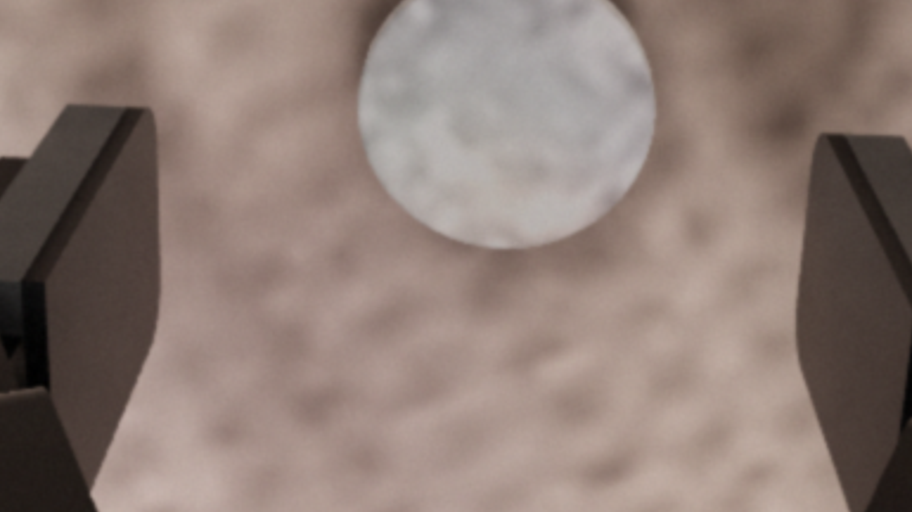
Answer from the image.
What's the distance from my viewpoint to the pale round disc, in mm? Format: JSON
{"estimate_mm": 167}
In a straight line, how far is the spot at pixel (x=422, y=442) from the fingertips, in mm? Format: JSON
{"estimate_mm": 41}
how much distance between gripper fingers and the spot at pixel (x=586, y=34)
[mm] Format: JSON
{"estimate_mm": 22}
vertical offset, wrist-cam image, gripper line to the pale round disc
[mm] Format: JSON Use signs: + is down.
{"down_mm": -3}
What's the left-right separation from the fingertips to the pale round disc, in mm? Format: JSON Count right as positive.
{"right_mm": 4}
